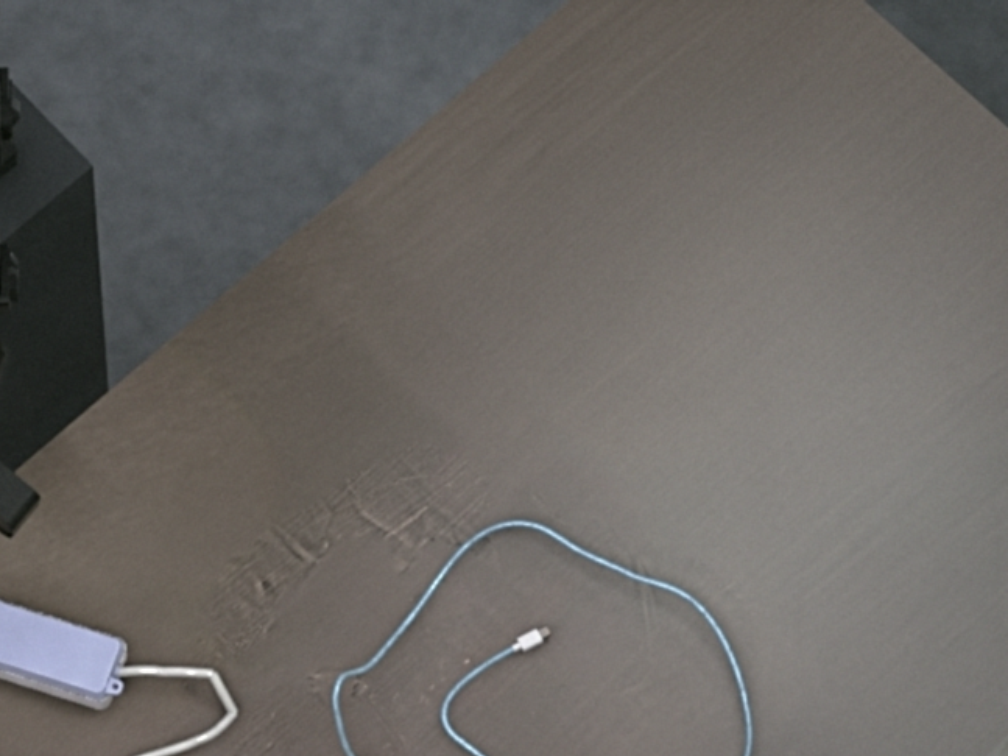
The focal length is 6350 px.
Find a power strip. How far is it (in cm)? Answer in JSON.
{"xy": [64, 644], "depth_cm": 451.4}
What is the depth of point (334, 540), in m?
4.571
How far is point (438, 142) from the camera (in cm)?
466.9
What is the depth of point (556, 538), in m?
4.554
